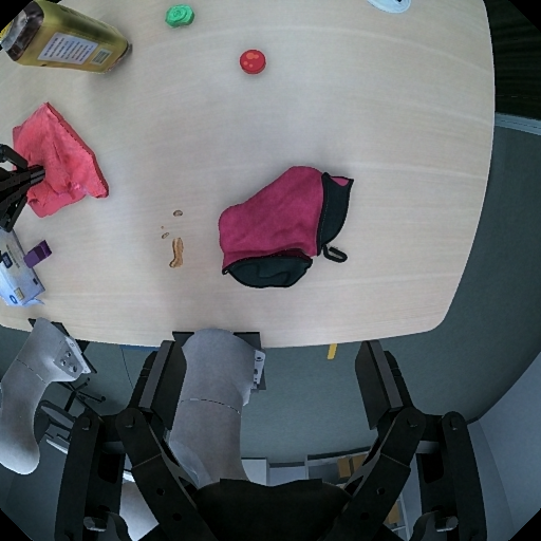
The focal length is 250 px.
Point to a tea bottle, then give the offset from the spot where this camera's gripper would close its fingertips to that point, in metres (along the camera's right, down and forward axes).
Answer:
(110, 44), offset (-0.178, -0.287, 0.035)

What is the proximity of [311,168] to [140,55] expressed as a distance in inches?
10.75

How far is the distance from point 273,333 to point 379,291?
205 millimetres

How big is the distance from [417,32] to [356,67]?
4.65 inches

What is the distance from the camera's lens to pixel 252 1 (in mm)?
168

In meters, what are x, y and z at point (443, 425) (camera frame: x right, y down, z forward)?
(0.063, 0.056, 0.062)

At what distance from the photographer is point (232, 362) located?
0.40 m

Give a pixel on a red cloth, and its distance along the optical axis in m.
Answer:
(59,189), 0.263 m

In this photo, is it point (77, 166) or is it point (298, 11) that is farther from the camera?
point (77, 166)

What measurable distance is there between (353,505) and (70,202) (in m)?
0.45

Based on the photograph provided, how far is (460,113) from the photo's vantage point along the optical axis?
22.9 centimetres

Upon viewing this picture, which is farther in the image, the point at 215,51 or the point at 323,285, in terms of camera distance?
the point at 323,285

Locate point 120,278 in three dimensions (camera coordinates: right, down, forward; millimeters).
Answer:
(-262, 14, 380)

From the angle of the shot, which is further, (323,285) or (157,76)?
(323,285)

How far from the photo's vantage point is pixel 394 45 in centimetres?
19.1

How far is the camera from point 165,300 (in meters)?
0.41

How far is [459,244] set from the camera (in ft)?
1.12

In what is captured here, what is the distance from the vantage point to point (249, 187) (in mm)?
304

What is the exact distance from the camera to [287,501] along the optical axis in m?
0.05
